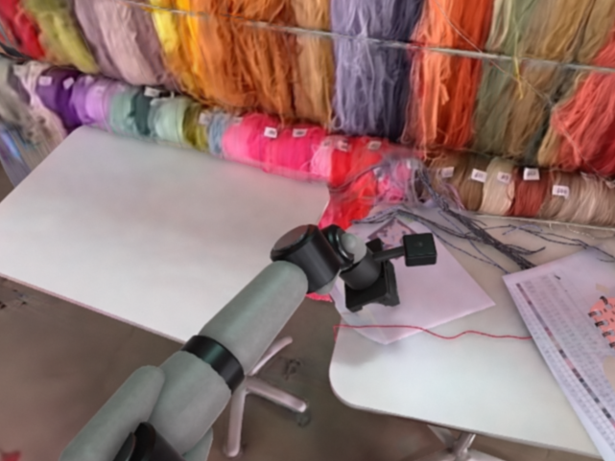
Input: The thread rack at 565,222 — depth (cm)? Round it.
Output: That's 78 cm.
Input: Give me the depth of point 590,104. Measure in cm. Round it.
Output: Looks like 68 cm.
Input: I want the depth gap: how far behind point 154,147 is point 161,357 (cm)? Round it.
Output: It's 72 cm deeper.
